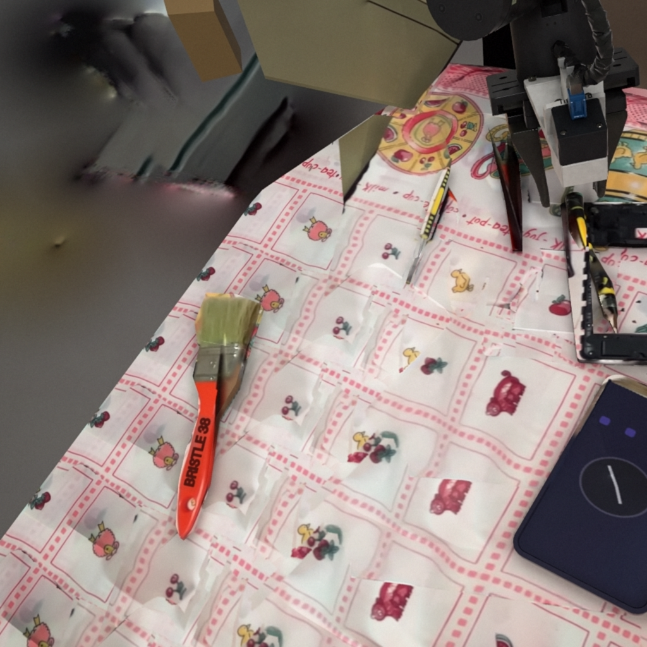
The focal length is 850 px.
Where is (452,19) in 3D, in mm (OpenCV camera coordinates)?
(80, -189, 527)

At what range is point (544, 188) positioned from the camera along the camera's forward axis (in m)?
0.637

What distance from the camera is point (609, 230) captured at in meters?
0.669

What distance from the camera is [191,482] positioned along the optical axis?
0.654m

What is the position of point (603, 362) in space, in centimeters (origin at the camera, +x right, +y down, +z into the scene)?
(20.2, 2.9, 61.2)

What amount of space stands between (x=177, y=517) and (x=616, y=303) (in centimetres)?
36.8

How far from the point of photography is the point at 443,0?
524mm

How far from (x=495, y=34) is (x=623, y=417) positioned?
2.107 feet

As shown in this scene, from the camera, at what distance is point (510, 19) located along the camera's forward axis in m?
0.520

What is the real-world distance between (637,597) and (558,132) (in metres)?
0.289

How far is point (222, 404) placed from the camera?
0.682 metres

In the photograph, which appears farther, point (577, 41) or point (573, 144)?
point (577, 41)

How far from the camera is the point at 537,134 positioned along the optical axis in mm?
600

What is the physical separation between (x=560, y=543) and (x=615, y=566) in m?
0.035

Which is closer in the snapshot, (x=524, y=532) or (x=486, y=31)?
(x=486, y=31)

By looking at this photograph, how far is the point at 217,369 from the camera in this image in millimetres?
701

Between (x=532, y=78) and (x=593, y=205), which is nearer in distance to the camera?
(x=532, y=78)
